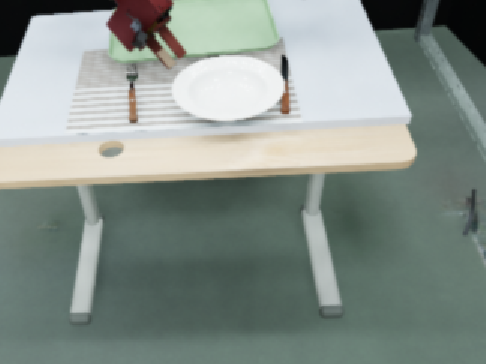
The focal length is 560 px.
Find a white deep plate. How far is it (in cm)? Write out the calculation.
Position in the image: (242, 96)
Edges: (172, 88), (285, 88)
Size in pixels = 285 - 172 = 113 px
Physical size ≈ 21.3 cm
Depth = focal length · physical size / size in pixels = 560 · 21.3 / 113 = 105.6 cm
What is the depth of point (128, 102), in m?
1.125
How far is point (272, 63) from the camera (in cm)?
117.1
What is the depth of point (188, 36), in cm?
127.1
